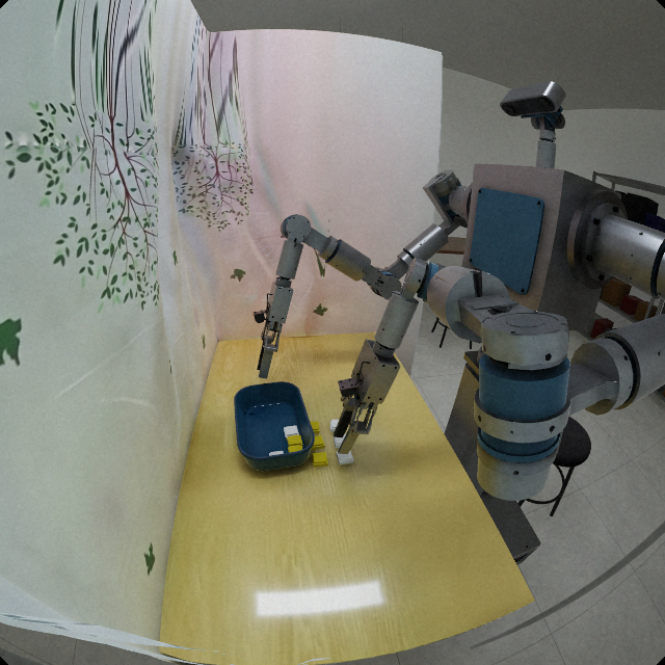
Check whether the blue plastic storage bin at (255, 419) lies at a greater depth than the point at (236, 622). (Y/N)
Y.
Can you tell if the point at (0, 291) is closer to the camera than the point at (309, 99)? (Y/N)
Y.
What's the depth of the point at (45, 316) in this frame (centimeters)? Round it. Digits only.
20
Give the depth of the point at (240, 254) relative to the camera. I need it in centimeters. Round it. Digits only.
92
